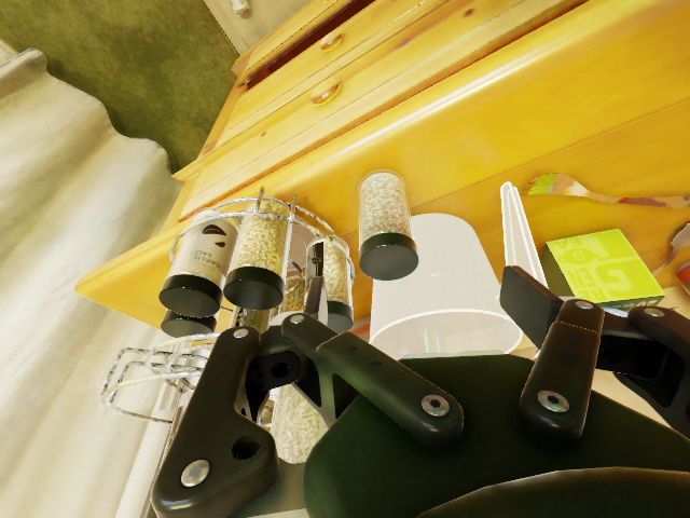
What left-right shift would put the TCP in line with the spice jar located at (260, 233), in cm? Left 10.0 centimetres
Shift the hand to face the spot at (455, 43): how much over and up or down, in cm? Right 7.7 centimetres and up 15.5 centimetres
how far is the spot at (549, 130) off the gripper centerline, left or right, in cm? Right 12.4 centimetres
Does the TCP fall short of the spice jar located at (260, 233) after 19 centimetres along its heading? Return a boolean. False
The spot at (442, 45) sideways from the fingers: how far, in cm? Right 6.6 centimetres
How far to go forward till I'm level with the spot at (455, 43), in cm? 22.7 centimetres
The spot at (442, 45) is how far from the camera, in cm? 33.0 centimetres
